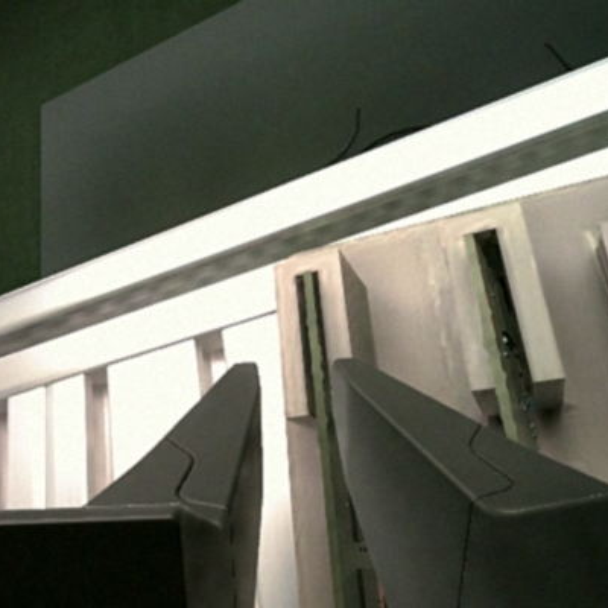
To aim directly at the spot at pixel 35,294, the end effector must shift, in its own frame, down.
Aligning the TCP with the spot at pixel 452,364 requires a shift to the right.
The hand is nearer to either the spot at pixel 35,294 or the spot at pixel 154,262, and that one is the spot at pixel 154,262.
